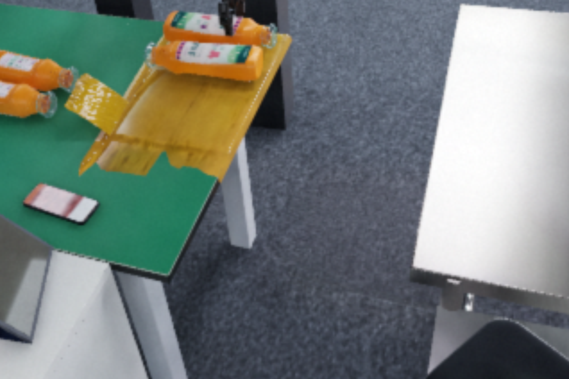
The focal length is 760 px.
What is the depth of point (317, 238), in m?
2.37
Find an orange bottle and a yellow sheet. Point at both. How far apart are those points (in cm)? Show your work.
Orange bottle: pixel (201, 59), depth: about 183.0 cm
Yellow sheet: pixel (219, 117), depth: about 176.0 cm
Offset across the image: about 14.7 cm
Depth offset = 183.0 - 176.0 = 7.0 cm
Straight-line distance = sqrt(offset across the image^2 + depth offset^2) = sqrt(14.7^2 + 7.0^2) = 16.3 cm
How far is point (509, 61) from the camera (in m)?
1.65
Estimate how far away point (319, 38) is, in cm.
314.5
